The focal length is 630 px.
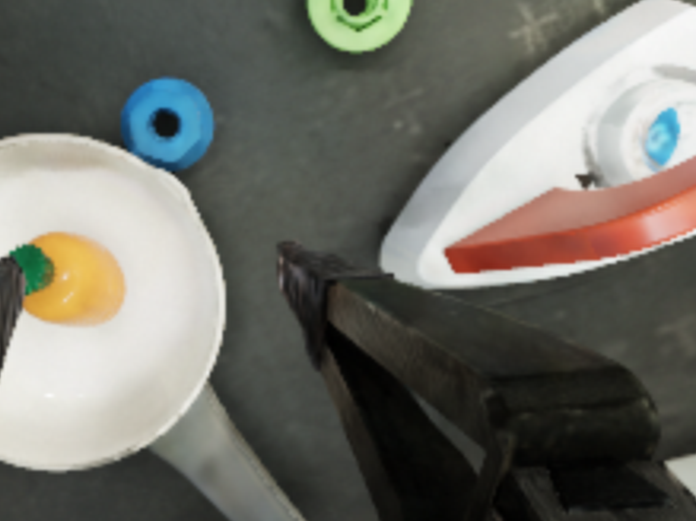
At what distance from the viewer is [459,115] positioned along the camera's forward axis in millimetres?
245

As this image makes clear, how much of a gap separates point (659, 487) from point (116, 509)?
21.9 cm

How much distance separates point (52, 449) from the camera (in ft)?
0.704

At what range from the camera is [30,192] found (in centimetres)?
21.1

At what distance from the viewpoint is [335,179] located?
0.240m

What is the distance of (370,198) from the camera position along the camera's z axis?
0.245 metres

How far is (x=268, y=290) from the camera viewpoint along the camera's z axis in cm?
24.4

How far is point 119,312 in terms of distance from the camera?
0.229 m

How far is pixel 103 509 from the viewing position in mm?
248

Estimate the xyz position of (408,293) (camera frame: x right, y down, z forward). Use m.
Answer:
(0.007, 0.005, 0.121)

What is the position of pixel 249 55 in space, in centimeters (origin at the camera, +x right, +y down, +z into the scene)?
(-3.9, -7.6, 22.2)

